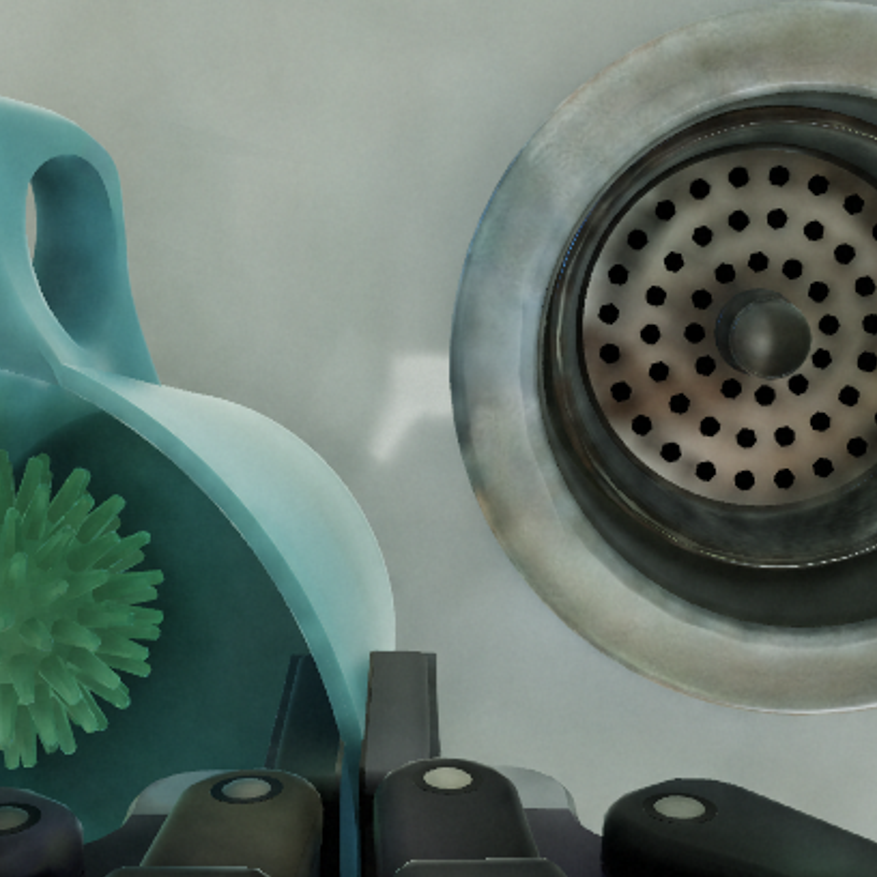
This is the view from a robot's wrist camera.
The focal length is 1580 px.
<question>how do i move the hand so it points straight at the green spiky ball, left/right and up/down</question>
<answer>left: 41 millimetres, up: 9 millimetres</answer>
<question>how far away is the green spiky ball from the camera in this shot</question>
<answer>about 194 millimetres</answer>
